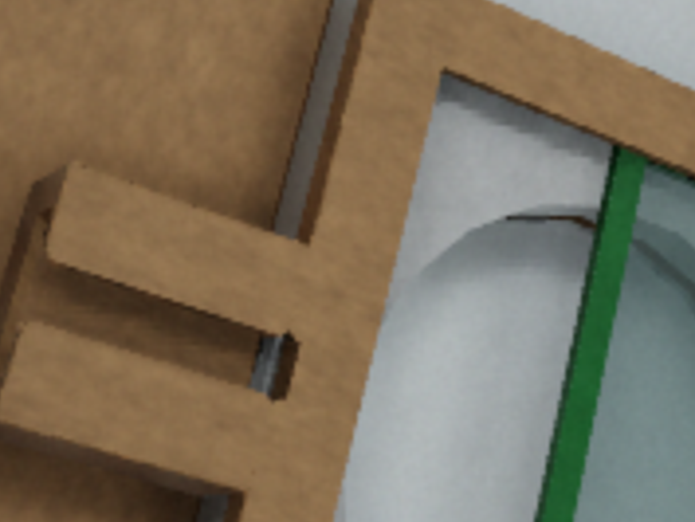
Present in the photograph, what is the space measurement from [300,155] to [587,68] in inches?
2.08

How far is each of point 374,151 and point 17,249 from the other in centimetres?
5.8

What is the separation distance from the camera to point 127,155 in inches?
12.36

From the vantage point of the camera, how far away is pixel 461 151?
326 mm

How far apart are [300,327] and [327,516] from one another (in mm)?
30

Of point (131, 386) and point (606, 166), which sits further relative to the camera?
point (606, 166)

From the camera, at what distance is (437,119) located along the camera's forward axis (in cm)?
32.5

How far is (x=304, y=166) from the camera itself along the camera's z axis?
318mm

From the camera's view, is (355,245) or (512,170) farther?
(512,170)

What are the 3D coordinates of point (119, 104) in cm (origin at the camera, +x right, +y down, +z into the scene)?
(-3.7, -2.6, 31.5)

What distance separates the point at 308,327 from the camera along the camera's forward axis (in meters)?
0.30

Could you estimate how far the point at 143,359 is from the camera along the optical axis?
289 millimetres

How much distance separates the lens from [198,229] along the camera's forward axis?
11.65 inches

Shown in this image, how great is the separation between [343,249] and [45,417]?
0.180 feet

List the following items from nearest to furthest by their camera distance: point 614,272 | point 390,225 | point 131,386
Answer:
point 131,386, point 390,225, point 614,272

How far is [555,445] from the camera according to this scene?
0.32m

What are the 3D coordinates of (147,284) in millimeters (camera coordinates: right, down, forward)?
(-30, 3, 291)
